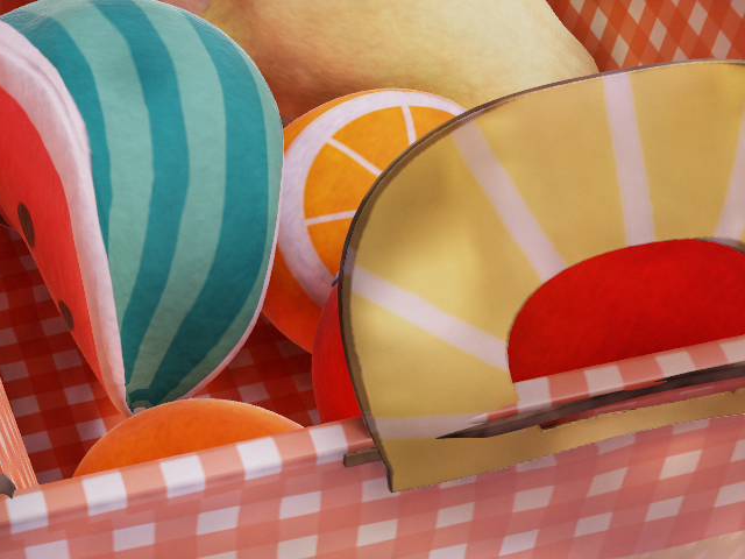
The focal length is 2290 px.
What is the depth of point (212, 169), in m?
0.370
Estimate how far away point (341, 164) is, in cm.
42.0
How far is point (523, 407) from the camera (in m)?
0.298
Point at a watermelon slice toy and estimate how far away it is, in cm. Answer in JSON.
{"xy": [70, 93], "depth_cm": 37.9}
